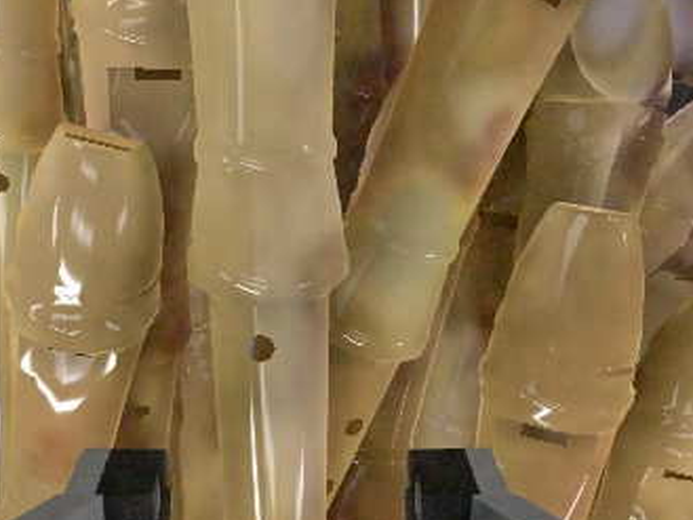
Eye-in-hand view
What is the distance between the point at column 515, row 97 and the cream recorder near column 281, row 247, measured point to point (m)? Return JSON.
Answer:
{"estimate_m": 0.058}
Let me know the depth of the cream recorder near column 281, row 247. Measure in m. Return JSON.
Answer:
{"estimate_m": 0.144}
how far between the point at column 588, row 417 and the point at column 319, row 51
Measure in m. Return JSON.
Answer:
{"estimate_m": 0.092}
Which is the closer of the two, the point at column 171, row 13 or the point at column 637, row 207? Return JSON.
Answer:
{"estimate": "point at column 171, row 13"}
